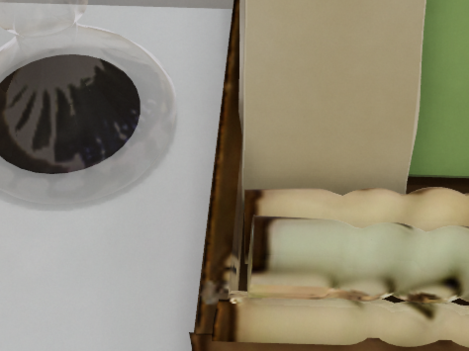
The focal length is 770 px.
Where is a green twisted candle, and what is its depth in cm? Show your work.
Position in the image: (277, 244)
Endpoints: (454, 299), (457, 225)
Size in the image = √((457 - 454)² + (299 - 225)²) = 74 px
Actual size ≈ 1.9 cm
Distance = focal length × actual size / size in the image = 770 × 1.9 / 74 = 19.8 cm
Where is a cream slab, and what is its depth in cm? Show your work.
Position in the image: (345, 71)
Endpoints: (239, 48), (421, 55)
Size in the image = √((421 - 239)² + (55 - 48)²) = 182 px
Actual size ≈ 5.1 cm
Distance = focal length × actual size / size in the image = 770 × 5.1 / 182 = 21.6 cm
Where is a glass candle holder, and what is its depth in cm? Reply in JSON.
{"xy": [112, 127], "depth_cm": 26.1}
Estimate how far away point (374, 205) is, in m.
0.214
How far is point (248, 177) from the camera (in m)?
0.225
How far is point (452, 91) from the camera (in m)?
0.233
